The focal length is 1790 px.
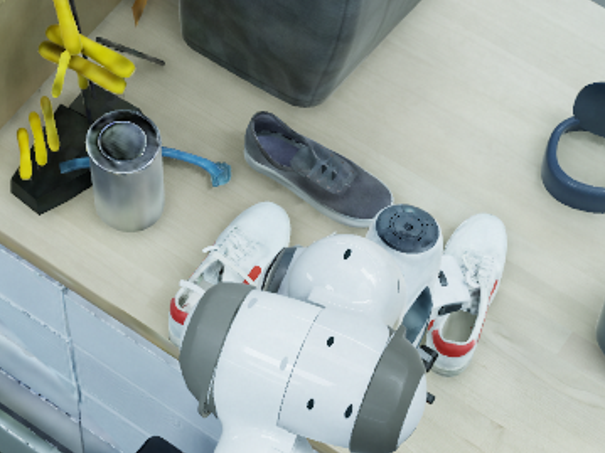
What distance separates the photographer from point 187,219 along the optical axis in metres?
2.42

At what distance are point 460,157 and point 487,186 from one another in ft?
0.19

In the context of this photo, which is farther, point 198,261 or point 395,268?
point 198,261

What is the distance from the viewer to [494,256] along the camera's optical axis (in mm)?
2358

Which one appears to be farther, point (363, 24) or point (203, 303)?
point (363, 24)

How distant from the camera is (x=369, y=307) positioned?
1.58 m

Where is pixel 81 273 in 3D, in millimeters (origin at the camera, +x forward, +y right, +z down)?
(2369, -292, 62)

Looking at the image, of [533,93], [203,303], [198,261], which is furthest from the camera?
[533,93]

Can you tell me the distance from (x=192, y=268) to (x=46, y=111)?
28.3 cm

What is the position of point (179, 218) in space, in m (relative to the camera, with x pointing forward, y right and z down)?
(2.420, -0.166, -0.011)

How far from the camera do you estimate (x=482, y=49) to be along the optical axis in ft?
8.49

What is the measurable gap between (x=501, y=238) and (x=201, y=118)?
0.45m

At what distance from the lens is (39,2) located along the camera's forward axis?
2375 mm

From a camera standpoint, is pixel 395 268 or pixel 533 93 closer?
pixel 395 268

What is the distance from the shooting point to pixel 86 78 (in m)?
2.33

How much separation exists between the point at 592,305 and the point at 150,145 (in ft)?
2.03

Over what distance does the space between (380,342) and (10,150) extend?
3.498 ft

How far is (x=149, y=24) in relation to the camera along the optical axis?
101.86 inches

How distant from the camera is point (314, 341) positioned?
4.960 feet

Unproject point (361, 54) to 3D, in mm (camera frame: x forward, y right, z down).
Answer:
(2510, 82, -240)

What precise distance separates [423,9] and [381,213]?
2.487 feet

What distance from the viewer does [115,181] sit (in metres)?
2.29

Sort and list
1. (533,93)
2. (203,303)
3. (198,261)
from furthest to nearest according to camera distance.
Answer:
(533,93) → (198,261) → (203,303)
